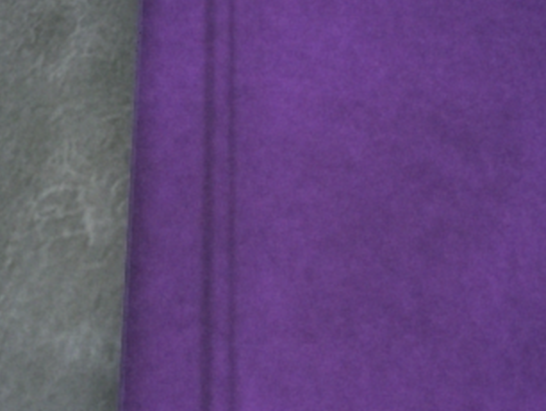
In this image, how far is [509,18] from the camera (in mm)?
188

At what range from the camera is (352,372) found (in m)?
0.15

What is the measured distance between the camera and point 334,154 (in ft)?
0.57

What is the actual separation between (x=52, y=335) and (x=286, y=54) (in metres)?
0.07

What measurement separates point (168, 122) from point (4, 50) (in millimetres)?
40

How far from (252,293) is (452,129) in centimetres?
5.2

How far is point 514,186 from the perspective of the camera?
16.9 centimetres

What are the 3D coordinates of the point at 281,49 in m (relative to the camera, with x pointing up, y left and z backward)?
(0.031, -0.002, -0.184)

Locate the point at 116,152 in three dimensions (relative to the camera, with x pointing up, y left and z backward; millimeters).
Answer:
(10, 30, -179)

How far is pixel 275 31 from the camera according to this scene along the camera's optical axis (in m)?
0.19

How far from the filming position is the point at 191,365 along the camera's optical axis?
0.15 metres

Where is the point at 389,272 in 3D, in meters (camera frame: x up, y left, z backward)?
(-0.012, -0.021, -0.161)

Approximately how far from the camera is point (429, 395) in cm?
15.0

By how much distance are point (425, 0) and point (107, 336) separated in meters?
0.09

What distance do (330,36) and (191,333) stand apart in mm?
69

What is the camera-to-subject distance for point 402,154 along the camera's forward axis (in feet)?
0.57

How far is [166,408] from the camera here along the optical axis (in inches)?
5.89
